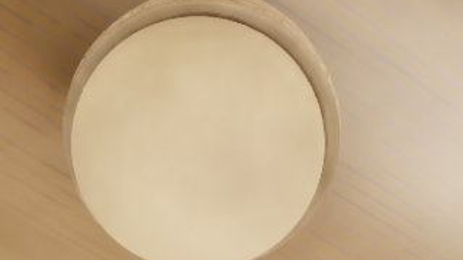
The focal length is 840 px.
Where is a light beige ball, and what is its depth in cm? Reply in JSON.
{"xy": [235, 115], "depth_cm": 11.9}
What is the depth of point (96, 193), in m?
0.13
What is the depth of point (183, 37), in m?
0.12
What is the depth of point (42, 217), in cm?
20.7
